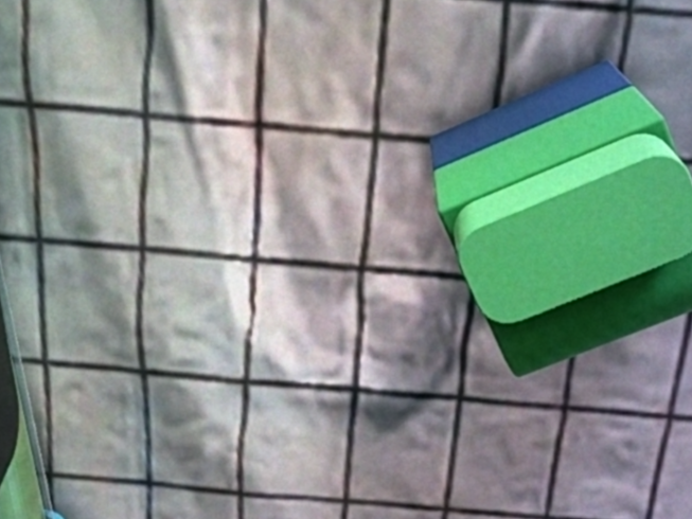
Input: What's the camera depth reading for the spot at pixel (536, 282)? Measure in m. A rough figure will do.
Output: 0.27 m
Input: What's the camera depth reading for the spot at pixel (604, 262)? Measure in m. A rough figure will do.
Output: 0.27 m
Input: What's the camera depth reading for the green blue block at (532, 229)? Measure in m. A rough figure will do.
Output: 0.27 m
Input: What's the camera depth reading for the spot at pixel (525, 317)? Measure in m. A rough figure will do.
Output: 0.28 m
